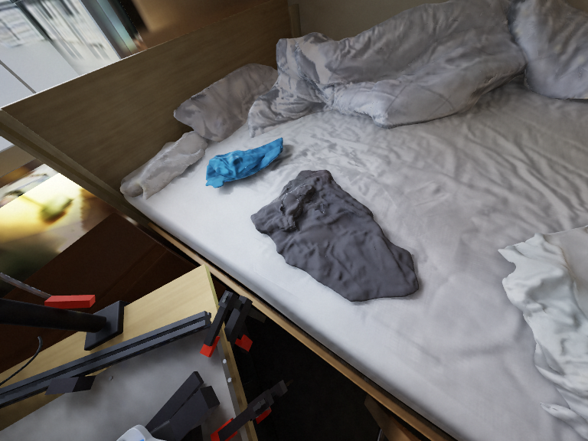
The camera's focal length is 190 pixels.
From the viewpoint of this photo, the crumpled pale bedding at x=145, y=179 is 74.7cm away.
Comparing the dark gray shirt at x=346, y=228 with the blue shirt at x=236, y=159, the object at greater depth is the blue shirt.
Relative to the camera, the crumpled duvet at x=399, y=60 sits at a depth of 82.0cm.
